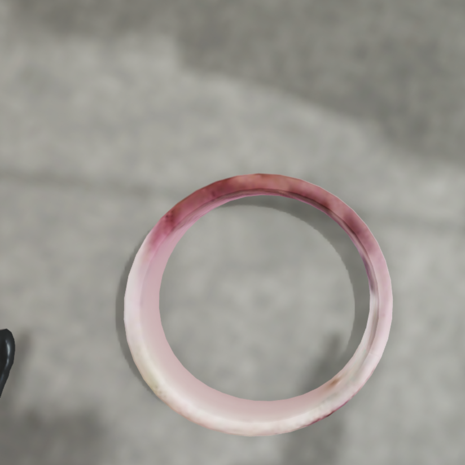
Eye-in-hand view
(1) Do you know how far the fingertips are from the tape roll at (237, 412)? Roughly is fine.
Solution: 8 cm
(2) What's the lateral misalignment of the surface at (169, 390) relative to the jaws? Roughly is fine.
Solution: left 3 cm
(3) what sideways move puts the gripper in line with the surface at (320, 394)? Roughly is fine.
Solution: right 1 cm
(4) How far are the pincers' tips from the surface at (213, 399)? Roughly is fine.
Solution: 8 cm
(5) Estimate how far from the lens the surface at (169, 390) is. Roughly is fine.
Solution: 17 cm
